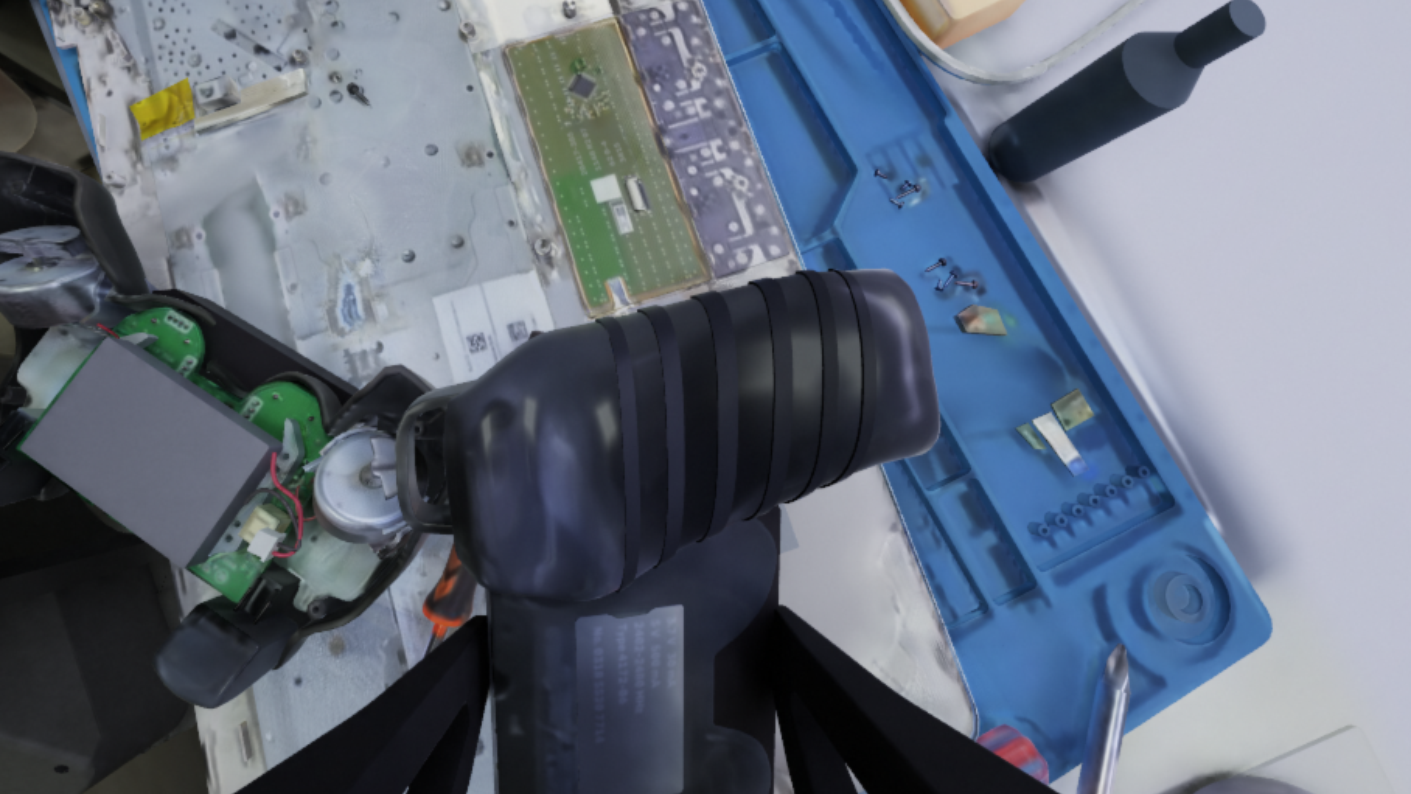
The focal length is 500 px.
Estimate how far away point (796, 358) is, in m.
0.07
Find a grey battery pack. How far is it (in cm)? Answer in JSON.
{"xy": [134, 463], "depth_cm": 12.6}
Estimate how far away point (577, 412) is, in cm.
7.6
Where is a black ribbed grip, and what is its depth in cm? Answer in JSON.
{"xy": [630, 437], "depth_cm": 7.4}
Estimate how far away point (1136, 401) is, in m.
0.18
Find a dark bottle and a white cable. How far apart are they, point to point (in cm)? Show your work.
Dark bottle: pixel (1018, 148), depth ≈ 18.4 cm
White cable: pixel (999, 78), depth ≈ 18.8 cm
Offset in the image plane ≈ 2.8 cm
Depth offset = 18.8 - 18.4 = 0.4 cm
Total distance = sqrt(offset in the image plane^2 + depth offset^2) = sqrt(2.8^2 + 0.4^2) = 2.8 cm
